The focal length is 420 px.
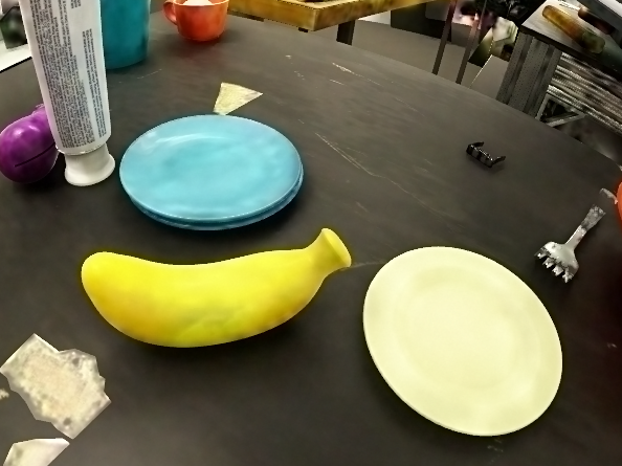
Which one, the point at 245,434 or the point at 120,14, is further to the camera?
the point at 120,14

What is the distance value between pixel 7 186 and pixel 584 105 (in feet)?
1.697

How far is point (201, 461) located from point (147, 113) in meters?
0.241

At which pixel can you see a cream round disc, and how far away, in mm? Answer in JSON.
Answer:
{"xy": [440, 310], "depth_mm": 180}

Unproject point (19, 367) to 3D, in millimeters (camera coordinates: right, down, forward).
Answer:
(-117, 53, 133)

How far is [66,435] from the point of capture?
4.69 inches

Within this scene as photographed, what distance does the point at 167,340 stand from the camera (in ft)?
0.449

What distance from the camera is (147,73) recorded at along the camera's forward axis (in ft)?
1.082

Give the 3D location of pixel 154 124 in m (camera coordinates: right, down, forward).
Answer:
(-0.107, -0.076, 0.269)

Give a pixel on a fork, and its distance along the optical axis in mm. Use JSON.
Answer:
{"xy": [554, 251], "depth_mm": 221}

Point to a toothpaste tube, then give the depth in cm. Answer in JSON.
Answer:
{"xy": [64, 0], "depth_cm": 14.6}

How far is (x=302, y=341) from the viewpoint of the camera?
0.535ft

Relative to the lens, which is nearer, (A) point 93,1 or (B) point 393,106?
(A) point 93,1

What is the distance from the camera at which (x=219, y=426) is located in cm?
13.3

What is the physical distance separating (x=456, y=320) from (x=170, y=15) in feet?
1.366

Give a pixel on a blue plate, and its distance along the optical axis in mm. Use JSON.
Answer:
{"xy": [182, 185], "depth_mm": 210}

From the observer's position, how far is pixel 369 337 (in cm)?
15.9

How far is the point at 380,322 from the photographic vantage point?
0.165 meters

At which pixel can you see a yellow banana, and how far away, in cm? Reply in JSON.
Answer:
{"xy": [148, 292], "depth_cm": 13.0}

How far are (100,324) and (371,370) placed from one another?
113 millimetres

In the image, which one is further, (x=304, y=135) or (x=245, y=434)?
(x=304, y=135)

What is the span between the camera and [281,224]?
0.210 metres
